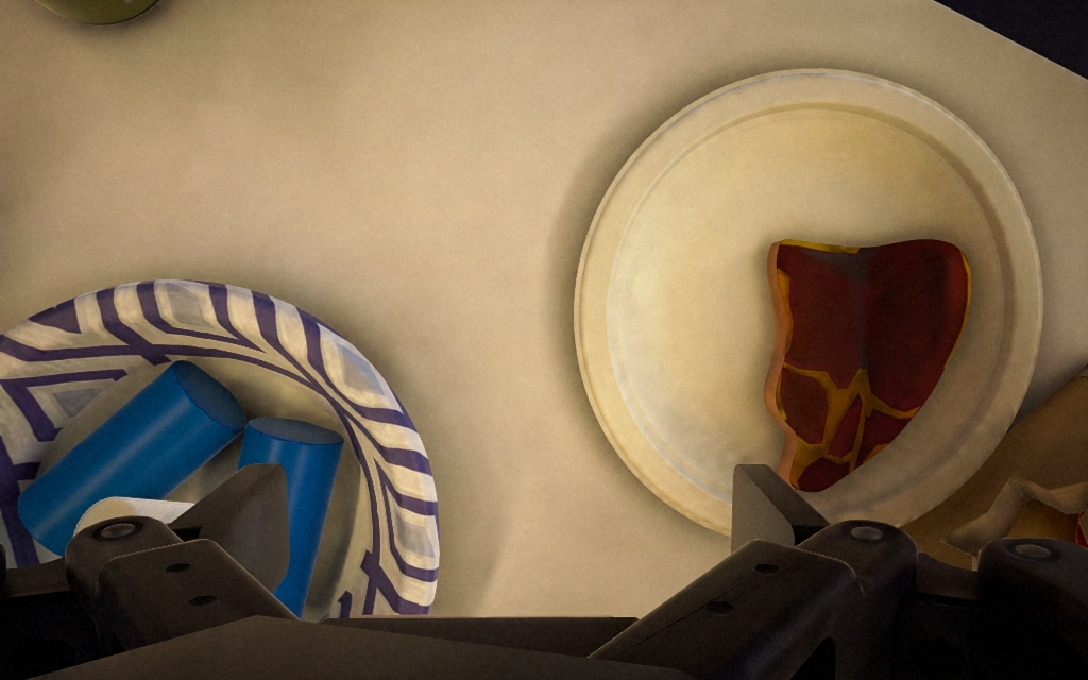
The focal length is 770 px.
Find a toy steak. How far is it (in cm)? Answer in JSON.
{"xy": [882, 356], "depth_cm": 25.1}
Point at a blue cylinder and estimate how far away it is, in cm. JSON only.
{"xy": [191, 428], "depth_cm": 22.2}
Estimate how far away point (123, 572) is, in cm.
7.7
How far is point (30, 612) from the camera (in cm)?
9.4
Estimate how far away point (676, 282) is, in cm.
25.6
